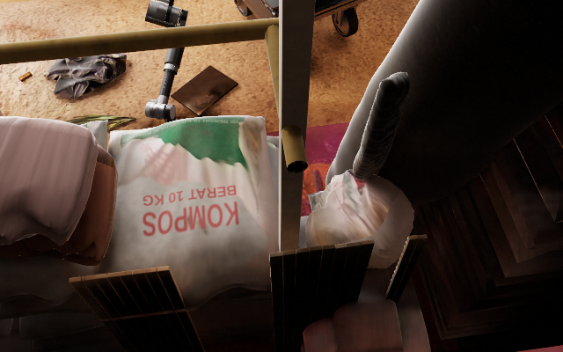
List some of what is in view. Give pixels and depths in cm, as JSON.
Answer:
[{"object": "dark brown board", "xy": [215, 87], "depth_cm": 225.9}]

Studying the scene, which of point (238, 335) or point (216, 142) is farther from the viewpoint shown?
point (238, 335)

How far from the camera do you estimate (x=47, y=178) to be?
36.20 inches

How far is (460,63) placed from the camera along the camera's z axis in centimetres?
76.2

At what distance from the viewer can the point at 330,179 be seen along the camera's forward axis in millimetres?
1802

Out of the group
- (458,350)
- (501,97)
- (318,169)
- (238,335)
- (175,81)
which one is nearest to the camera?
(501,97)

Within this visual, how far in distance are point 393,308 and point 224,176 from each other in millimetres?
459

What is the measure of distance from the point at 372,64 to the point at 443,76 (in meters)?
1.570

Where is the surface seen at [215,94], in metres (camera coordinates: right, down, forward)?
(-0.271, -0.337, 2.236)

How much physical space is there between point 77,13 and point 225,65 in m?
0.799

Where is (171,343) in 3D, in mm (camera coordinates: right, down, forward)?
(-247, 377, 1217)

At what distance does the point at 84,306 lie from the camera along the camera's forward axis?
1.128 metres

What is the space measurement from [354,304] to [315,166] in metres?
0.940

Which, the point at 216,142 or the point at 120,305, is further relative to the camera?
the point at 216,142

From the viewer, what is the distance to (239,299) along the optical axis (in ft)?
4.407

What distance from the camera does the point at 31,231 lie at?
0.905 meters

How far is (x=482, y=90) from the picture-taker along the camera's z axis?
31.51 inches

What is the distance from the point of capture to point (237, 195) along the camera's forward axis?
1.103m
